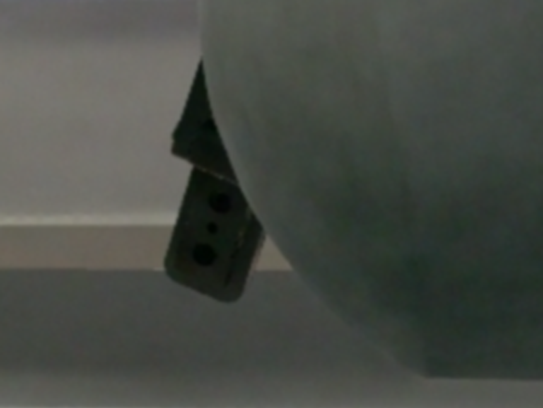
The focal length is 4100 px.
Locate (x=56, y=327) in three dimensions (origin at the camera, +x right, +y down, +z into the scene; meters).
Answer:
(-0.073, 0.042, 1.391)

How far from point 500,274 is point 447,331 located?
0.048 feet

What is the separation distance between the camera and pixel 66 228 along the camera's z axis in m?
1.30

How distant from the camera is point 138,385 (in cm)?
133.5

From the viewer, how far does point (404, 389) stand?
1.30m

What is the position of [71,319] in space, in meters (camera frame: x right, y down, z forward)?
(-0.068, 0.039, 1.395)

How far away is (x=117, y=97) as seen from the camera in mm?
1397

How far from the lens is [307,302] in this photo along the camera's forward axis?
1374 millimetres

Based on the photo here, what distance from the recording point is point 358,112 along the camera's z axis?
536 millimetres

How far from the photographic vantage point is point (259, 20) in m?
0.55

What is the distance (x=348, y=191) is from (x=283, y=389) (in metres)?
0.77

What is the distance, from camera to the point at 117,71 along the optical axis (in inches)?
55.96

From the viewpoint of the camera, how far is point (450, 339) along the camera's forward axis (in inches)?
21.85

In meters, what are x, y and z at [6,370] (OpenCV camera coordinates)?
(-0.088, 0.055, 1.364)
